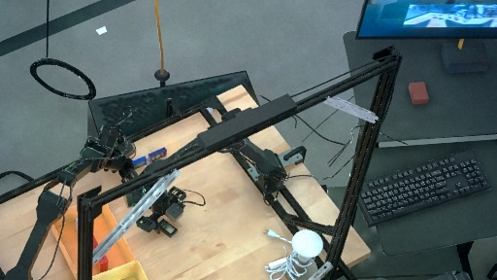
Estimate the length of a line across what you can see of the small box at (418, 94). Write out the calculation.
Real size ≈ 7.5 cm
Edges: (415, 82), (421, 103)
Size in the image = sqrt((421 - 415)^2 + (103 - 82)^2) = 22 px
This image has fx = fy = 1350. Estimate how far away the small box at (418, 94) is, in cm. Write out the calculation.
Depth = focal length * real size / size in the image = 1350 * 7.5 / 22 = 460.2 cm
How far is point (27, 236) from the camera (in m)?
4.125
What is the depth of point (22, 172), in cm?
525.4
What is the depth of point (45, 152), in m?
5.320
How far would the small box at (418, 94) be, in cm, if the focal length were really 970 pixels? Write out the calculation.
Depth = focal length * real size / size in the image = 970 * 7.5 / 22 = 330.7 cm
